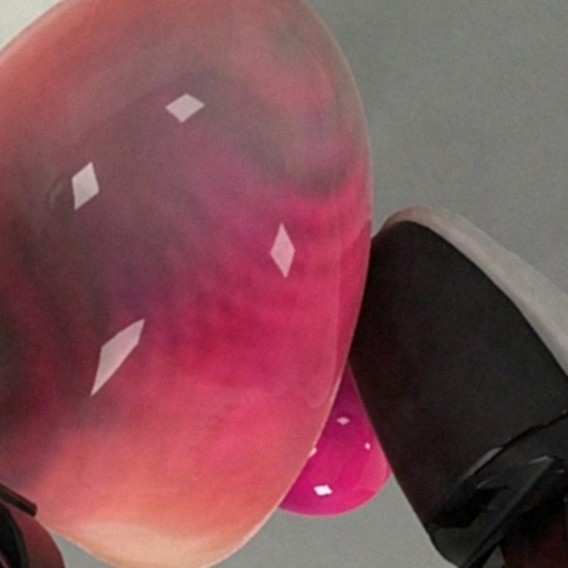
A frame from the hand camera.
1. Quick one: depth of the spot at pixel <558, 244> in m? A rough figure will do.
About 0.45 m.
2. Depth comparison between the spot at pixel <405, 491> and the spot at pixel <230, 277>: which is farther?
The spot at pixel <405, 491>.
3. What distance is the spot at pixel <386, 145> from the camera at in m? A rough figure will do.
About 0.37 m.
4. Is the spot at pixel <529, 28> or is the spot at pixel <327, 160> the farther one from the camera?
The spot at pixel <529, 28>.
